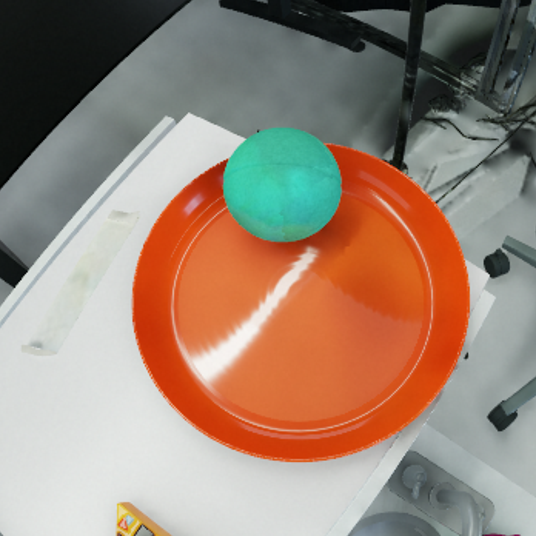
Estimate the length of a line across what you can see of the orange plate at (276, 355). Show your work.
Physical span ≈ 18.4 cm
Edges: (134, 332), (468, 279)
Span in the image = √((468 - 134)² + (332 - 279)²) = 338 px
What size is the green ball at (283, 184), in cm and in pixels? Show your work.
Physical span ≈ 6.1 cm
Edges: (223, 184), (340, 184)
Span in the image = 340 - 223 = 117 px
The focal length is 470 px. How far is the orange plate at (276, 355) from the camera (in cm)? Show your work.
Distance from the camera = focal length × physical span / span in the image = 470 × 18.4 / 338 = 25.6 cm
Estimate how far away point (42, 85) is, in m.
0.58
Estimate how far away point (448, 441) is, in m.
0.55
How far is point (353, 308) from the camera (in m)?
0.25
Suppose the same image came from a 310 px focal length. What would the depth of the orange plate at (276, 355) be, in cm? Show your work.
Distance from the camera = focal length × physical span / span in the image = 310 × 18.4 / 338 = 16.9 cm
